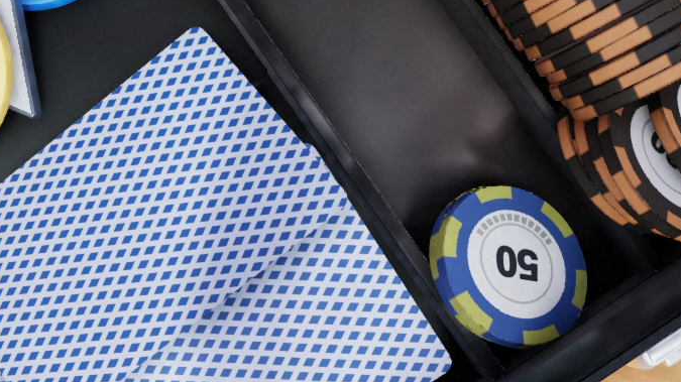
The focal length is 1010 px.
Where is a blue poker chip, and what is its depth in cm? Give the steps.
Location: (484, 274)
Opposite edges: (473, 191), (549, 342)
Size in the image = √((549 - 473)² + (342 - 191)²) = 169 px
True size ≈ 3.9 cm
Depth = focal length · true size / size in the image = 1010 · 3.9 / 169 = 23.3 cm
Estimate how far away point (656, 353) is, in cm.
22.2
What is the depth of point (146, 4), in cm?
25.1
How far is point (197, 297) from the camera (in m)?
0.23
